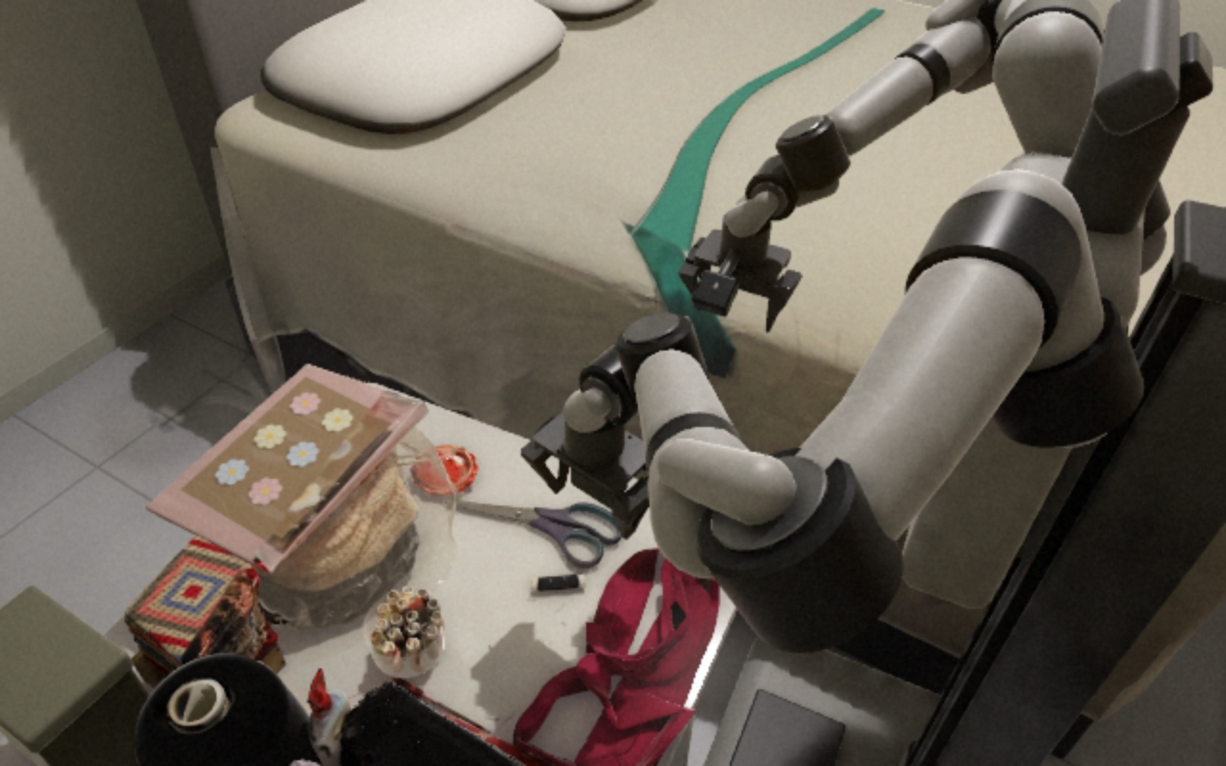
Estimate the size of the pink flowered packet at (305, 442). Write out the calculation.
Physical size ≈ 24.8 cm
Edge pixels: (209, 539), (365, 383)
Apparent size = √((365 − 209)² + (539 − 383)²) = 221 px
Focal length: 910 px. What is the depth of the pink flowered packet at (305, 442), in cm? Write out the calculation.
Distance = focal length × physical size / apparent size = 910 × 24.8 / 221 = 102.1 cm
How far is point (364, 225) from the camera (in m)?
1.660
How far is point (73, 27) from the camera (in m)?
2.035
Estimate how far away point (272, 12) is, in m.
1.856
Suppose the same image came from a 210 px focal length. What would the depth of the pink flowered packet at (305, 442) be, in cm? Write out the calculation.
Distance = focal length × physical size / apparent size = 210 × 24.8 / 221 = 23.6 cm
